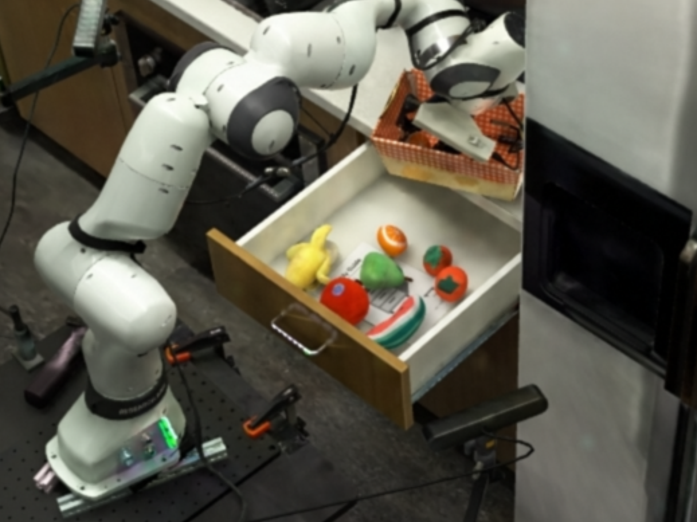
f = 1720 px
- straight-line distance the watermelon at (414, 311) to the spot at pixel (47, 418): 0.63 m
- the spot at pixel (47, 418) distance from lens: 2.79 m
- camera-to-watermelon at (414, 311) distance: 2.85 m
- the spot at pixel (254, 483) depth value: 2.68 m
